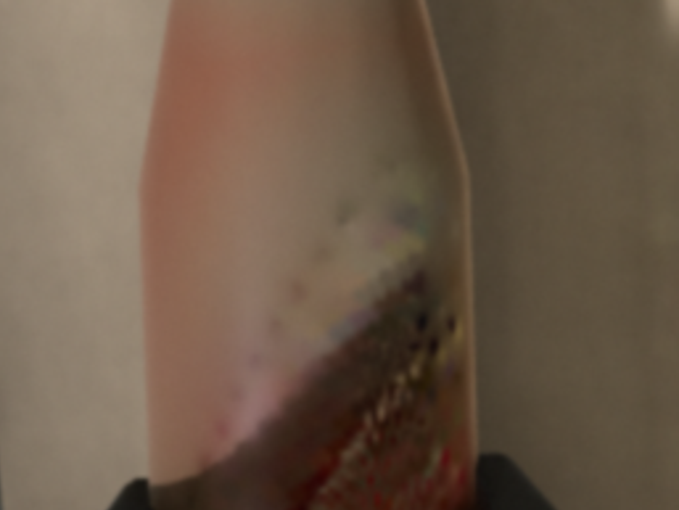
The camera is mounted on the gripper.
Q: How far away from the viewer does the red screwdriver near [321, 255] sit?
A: around 0.094 meters
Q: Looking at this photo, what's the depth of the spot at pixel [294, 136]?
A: around 0.094 meters
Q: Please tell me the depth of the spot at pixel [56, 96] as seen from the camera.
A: around 0.149 meters
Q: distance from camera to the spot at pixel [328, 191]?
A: around 0.094 meters
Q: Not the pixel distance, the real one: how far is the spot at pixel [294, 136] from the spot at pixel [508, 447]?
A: around 0.059 meters
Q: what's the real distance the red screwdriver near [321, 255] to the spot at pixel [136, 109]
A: around 0.058 meters
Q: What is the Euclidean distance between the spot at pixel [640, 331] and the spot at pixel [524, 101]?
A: around 0.026 meters
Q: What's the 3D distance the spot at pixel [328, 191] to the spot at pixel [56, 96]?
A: around 0.064 meters
